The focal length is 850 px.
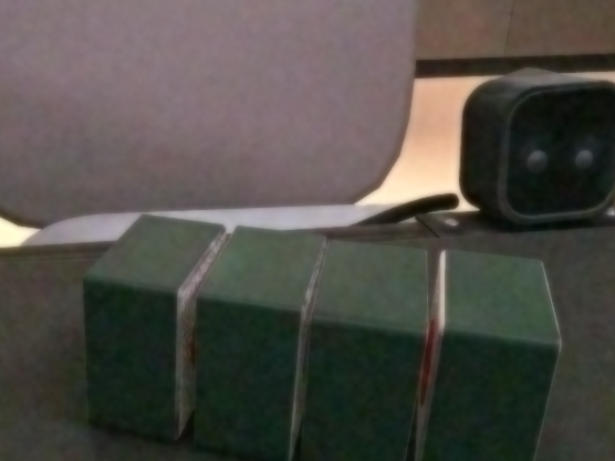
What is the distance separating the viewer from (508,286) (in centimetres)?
17.6

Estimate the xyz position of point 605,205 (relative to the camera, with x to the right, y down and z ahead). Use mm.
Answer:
(98, -8, 307)

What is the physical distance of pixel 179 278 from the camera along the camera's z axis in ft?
0.56

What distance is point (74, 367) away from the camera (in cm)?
20.4

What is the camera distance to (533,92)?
0.29 m

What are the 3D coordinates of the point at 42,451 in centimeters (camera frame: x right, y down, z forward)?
(-5.6, 4.7, 17.3)

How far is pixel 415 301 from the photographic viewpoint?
0.17 metres

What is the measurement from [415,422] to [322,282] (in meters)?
0.04

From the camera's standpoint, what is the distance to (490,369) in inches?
6.35

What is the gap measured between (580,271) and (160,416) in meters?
0.15

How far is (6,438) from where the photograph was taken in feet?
0.58

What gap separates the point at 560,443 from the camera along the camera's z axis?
19.5cm

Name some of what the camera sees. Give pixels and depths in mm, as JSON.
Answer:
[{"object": "green sushi slice", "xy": [387, 302], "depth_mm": 168}, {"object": "green block", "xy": [459, 425], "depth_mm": 167}]

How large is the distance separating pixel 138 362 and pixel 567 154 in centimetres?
18.0
